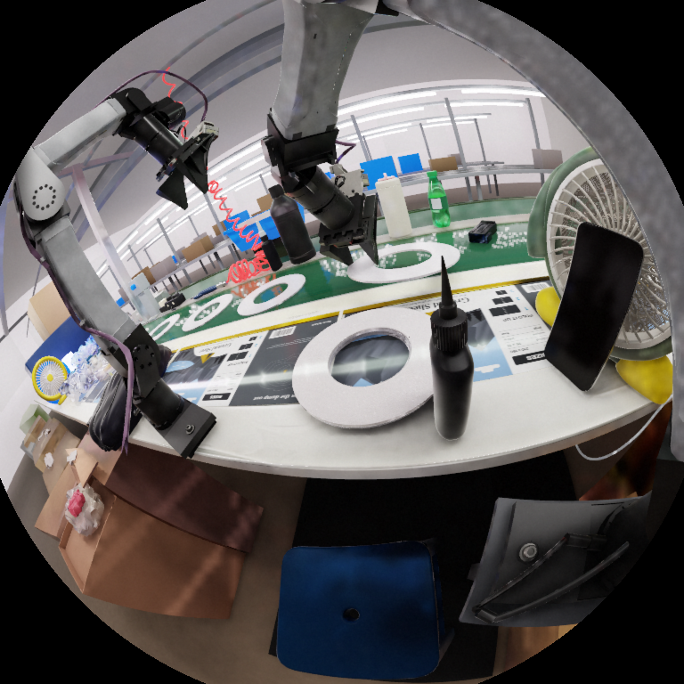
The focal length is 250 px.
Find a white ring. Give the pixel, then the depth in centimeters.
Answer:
[367,267], 41.8 centimeters

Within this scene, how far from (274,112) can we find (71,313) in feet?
1.117

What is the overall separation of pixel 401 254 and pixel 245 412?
1.607 ft

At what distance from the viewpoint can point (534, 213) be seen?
21.3cm

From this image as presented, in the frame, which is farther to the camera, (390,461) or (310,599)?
(310,599)

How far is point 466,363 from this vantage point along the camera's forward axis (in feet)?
0.488

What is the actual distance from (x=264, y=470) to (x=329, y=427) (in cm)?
9.5

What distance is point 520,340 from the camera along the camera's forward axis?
0.255 metres

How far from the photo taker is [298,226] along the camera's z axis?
0.705 metres

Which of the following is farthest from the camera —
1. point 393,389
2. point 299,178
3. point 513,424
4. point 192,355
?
point 192,355

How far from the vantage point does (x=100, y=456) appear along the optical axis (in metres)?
0.431

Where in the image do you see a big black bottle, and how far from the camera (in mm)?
(299, 243), 729 mm

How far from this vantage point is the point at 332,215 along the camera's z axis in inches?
13.32

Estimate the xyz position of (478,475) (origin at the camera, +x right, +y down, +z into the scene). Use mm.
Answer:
(494, 481, 736)

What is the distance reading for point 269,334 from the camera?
1.512 ft

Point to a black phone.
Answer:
[599,326]

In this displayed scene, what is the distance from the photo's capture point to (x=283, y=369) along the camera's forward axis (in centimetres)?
36.2

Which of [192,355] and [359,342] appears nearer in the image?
[359,342]

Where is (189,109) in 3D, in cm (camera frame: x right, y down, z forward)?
(-74.9, -114.2, 69.7)

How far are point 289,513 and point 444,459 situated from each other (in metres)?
0.929

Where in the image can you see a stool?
(323, 607)
